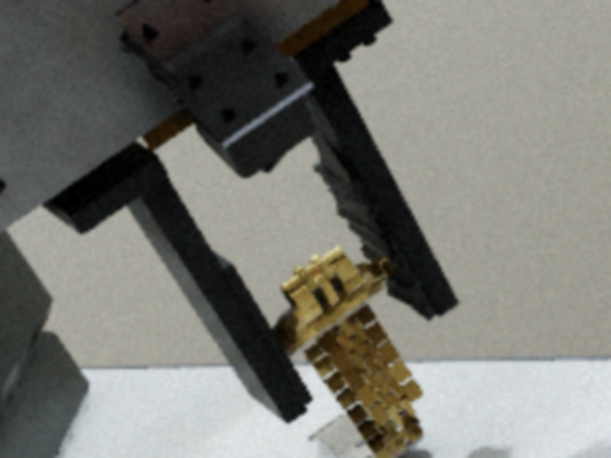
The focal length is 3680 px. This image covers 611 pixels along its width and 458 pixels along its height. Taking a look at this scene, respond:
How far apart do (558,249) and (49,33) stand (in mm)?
1923

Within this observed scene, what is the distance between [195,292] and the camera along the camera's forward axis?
95.7cm

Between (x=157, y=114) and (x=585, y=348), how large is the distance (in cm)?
191.6

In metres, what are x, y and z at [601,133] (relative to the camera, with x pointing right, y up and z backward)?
(0.227, 0.073, -2.816)

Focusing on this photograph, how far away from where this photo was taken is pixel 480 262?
2.80m

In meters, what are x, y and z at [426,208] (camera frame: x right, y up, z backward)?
(0.092, 0.015, -2.788)

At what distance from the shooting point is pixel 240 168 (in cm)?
90.6

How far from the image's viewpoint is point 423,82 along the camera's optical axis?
9.135ft

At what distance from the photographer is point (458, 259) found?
2795 mm

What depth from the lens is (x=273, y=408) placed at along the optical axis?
0.97 m

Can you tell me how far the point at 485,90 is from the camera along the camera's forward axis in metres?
2.79

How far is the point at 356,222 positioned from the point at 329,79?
0.156ft

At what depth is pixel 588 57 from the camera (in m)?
2.81

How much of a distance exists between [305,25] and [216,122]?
5.0cm
